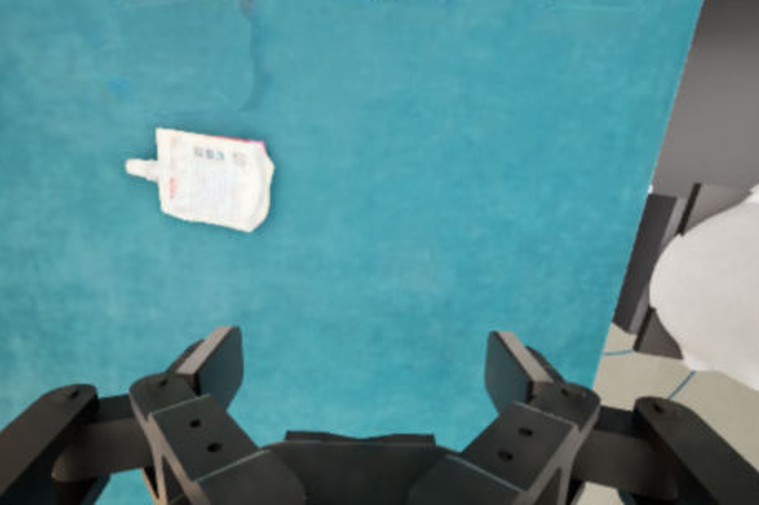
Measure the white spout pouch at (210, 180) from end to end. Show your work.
True size ≈ 11.6 cm
Endpoints: (146, 172), (269, 188)
Apparent size = sqrt((269 - 146)^2 + (188 - 172)^2) = 124 px
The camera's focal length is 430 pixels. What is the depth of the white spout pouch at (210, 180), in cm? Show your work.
Distance = focal length * true size / apparent size = 430 * 11.6 / 124 = 40.2 cm
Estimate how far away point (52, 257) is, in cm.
45.0
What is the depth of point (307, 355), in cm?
46.5
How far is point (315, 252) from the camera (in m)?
0.432
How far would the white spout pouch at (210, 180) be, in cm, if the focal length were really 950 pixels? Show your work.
Distance = focal length * true size / apparent size = 950 * 11.6 / 124 = 88.9 cm
